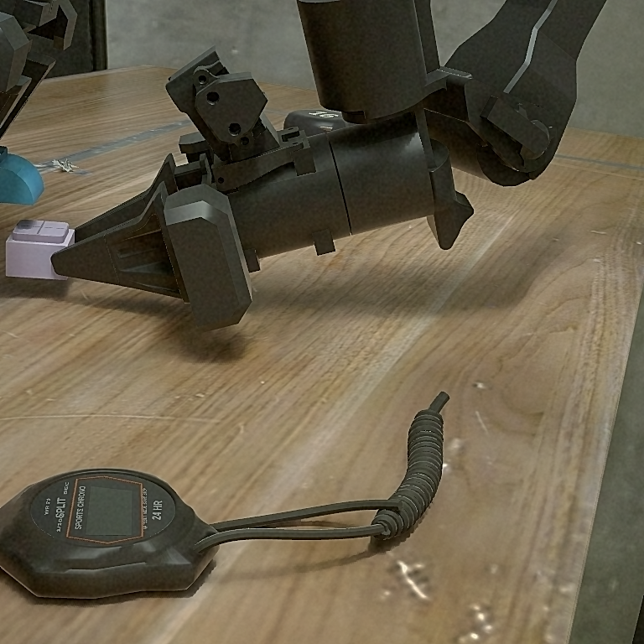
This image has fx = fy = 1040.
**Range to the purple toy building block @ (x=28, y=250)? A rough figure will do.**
55 cm

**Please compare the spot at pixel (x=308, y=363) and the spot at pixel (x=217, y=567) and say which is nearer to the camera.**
the spot at pixel (x=217, y=567)

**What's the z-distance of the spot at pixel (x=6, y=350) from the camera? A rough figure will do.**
49 cm

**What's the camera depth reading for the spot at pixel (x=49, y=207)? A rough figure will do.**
73 cm

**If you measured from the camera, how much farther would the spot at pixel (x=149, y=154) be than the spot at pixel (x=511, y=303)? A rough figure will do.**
30 cm

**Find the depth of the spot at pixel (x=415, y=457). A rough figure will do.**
41 cm

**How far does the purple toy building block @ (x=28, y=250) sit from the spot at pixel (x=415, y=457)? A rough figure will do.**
25 cm

